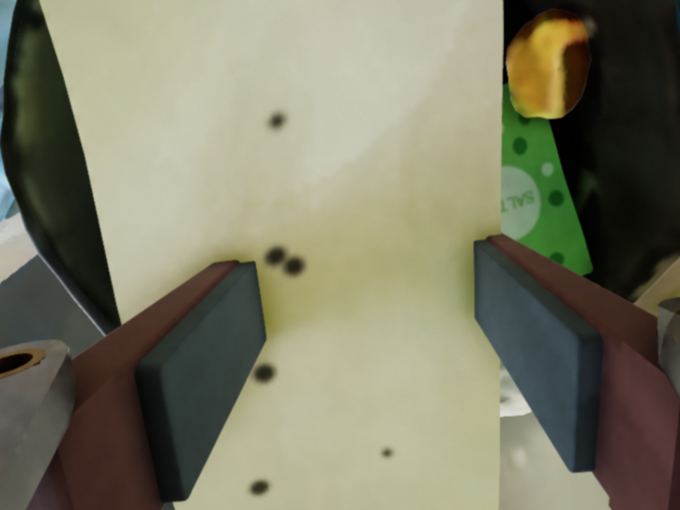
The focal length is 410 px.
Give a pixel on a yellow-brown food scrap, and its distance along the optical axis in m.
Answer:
(564, 59), 0.170 m

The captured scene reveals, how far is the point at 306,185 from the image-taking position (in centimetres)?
9.0

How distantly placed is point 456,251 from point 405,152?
1.02 inches

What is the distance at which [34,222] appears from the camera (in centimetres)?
17.7

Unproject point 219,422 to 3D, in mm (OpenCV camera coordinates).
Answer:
(-18, 26, 68)

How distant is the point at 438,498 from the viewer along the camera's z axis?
0.363ft

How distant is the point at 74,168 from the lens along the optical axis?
187 millimetres

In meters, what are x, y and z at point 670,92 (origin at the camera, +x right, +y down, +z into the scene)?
(0.129, -0.064, 0.146)

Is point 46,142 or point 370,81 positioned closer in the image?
point 370,81

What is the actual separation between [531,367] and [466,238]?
3.7 centimetres

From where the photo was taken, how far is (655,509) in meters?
0.040

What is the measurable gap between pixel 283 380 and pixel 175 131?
60 mm

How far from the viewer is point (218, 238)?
90mm

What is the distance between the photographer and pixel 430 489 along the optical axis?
0.110 m

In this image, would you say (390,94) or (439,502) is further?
(439,502)

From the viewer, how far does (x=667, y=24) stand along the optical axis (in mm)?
130

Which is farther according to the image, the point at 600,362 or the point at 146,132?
the point at 146,132

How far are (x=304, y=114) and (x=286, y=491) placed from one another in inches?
3.67
